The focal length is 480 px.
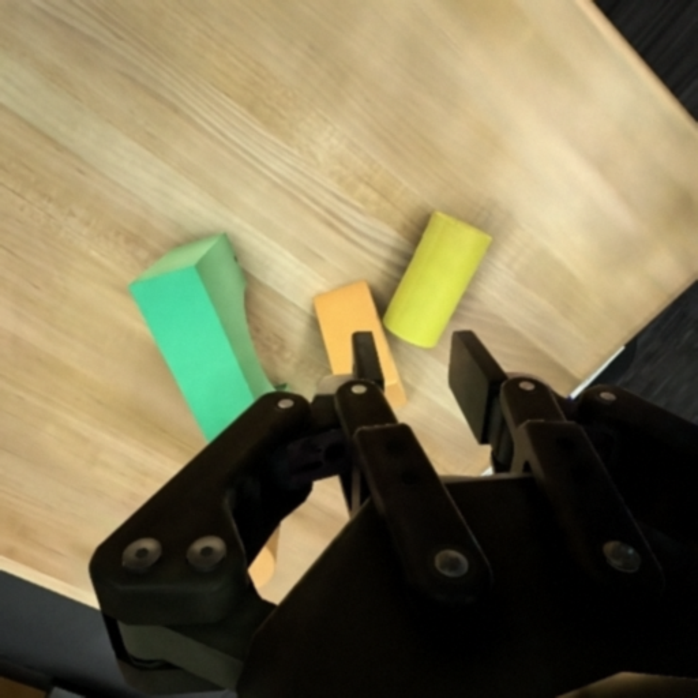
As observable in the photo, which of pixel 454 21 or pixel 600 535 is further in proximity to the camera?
pixel 454 21

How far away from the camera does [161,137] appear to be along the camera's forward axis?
27.7cm

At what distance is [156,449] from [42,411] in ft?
0.277

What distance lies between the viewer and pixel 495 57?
0.266m

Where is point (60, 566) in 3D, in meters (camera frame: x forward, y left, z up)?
(0.425, 0.255, -0.192)

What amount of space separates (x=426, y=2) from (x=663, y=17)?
121.6cm

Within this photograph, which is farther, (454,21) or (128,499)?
(128,499)

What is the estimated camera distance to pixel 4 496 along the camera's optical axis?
389 mm

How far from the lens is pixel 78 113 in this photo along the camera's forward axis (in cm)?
27.1

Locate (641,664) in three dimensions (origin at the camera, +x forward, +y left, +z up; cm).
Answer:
(6.3, -3.8, -4.1)

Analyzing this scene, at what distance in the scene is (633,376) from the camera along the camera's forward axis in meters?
1.501

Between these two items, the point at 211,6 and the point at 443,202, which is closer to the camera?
the point at 211,6

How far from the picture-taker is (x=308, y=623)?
6.8 centimetres

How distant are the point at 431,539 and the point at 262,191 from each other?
26.1 cm

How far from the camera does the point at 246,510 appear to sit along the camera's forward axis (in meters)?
0.100

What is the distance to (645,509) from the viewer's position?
0.116 metres
